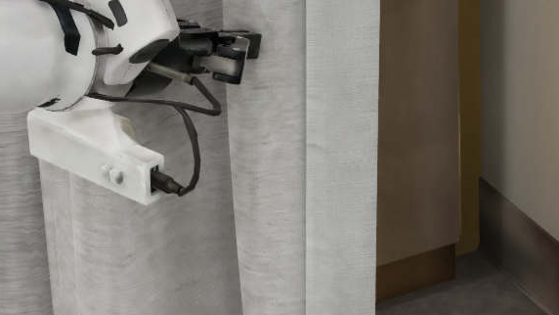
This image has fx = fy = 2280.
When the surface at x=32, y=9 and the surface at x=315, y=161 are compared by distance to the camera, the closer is the surface at x=32, y=9.
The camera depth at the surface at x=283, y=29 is 1.86 meters.
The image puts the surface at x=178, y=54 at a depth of 1.74 meters.
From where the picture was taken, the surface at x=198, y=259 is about 2.02 meters away.
